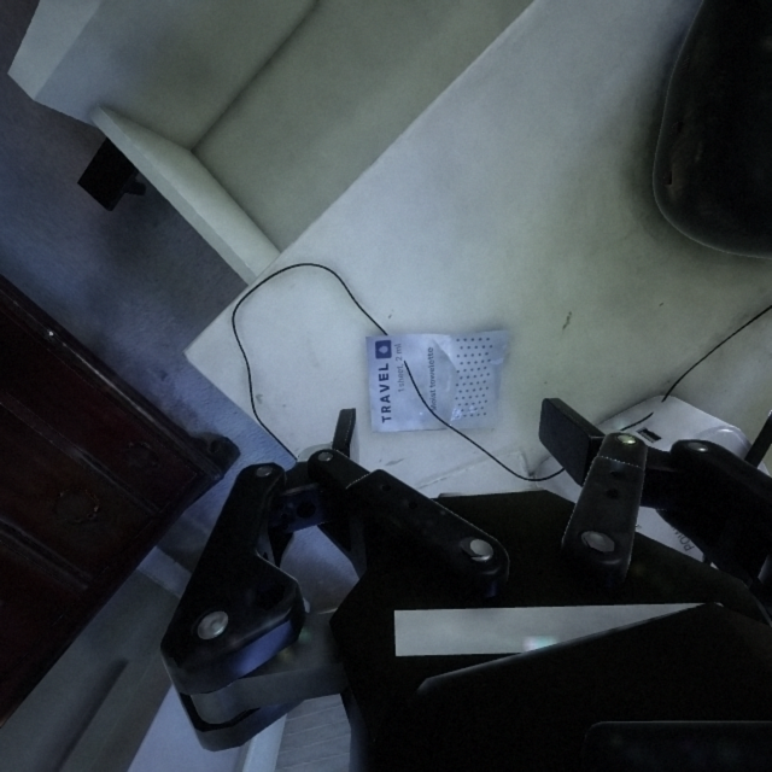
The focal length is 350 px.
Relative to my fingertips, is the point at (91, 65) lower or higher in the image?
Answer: higher
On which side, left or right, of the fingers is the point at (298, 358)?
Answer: left
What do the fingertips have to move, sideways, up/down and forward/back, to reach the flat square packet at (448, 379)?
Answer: right: 7mm, up: 5mm, forward: 30mm
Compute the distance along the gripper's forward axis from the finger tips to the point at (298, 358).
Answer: roughly 36mm
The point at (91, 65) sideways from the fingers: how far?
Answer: left: 191mm
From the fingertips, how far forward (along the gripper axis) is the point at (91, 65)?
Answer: roughly 94mm
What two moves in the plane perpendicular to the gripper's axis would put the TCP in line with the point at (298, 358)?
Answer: left: 78mm, up: 16mm
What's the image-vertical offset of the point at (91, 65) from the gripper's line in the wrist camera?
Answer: up: 170mm
